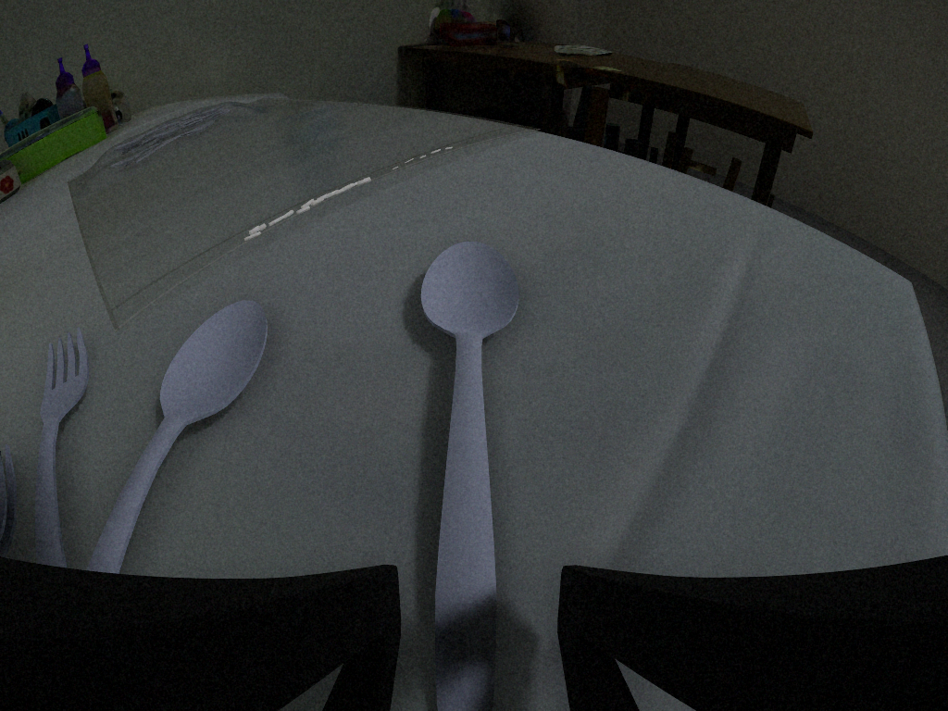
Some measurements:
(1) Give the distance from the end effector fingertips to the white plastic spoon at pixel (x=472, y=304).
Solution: 9.6 centimetres
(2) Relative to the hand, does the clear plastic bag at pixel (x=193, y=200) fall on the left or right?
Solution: left
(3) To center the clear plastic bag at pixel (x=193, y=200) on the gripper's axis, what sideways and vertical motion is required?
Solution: left by 17.7 centimetres, then up by 14.5 centimetres
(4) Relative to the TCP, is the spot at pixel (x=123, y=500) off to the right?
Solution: no
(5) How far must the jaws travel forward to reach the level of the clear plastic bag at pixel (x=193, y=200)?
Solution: 15.3 centimetres
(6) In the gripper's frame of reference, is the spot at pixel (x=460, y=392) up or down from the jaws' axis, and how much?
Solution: up by 3.5 centimetres
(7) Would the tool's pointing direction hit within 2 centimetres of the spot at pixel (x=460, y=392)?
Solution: no
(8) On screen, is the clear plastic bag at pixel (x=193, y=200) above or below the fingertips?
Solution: above
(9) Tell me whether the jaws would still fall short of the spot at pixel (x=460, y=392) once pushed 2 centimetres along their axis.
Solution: yes
